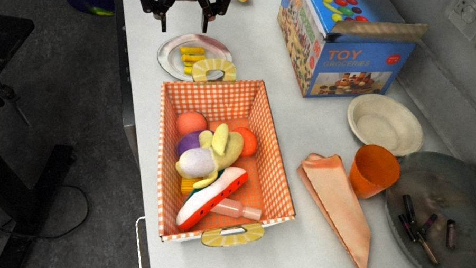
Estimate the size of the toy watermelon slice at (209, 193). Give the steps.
Physical span ≈ 12.2 cm
Edge pixels: (176, 221), (239, 168)
Span in the image = √((239 − 176)² + (221 − 168)²) = 82 px
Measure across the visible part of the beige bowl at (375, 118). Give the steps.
Physical span ≈ 15.9 cm
Edge pixels: (347, 108), (423, 140)
Span in the image = √((423 − 347)² + (140 − 108)²) = 82 px
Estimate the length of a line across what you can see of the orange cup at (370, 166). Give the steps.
Physical span ≈ 7.8 cm
Edge pixels: (361, 147), (382, 190)
Span in the image = √((382 − 361)² + (190 − 147)²) = 48 px
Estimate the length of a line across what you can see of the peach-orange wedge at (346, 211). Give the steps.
Physical span ≈ 6.1 cm
Edge pixels: (328, 223), (359, 204)
Span in the image = √((359 − 328)² + (223 − 204)²) = 36 px
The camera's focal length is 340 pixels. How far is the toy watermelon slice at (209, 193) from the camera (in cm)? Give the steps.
Distance = focal length × physical span / span in the image = 340 × 12.2 / 82 = 50.6 cm
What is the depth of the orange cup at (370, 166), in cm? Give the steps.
Distance = focal length × physical span / span in the image = 340 × 7.8 / 48 = 55.2 cm
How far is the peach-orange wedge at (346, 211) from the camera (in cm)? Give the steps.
Distance = focal length × physical span / span in the image = 340 × 6.1 / 36 = 57.6 cm
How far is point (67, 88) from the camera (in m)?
1.736
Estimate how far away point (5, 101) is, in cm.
163.1
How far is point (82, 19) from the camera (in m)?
2.077
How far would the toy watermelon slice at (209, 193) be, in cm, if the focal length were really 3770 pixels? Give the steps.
Distance = focal length × physical span / span in the image = 3770 × 12.2 / 82 = 560.9 cm
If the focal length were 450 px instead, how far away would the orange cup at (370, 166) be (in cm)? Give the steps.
Distance = focal length × physical span / span in the image = 450 × 7.8 / 48 = 73.1 cm
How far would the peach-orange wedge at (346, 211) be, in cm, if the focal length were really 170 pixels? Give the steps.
Distance = focal length × physical span / span in the image = 170 × 6.1 / 36 = 28.8 cm
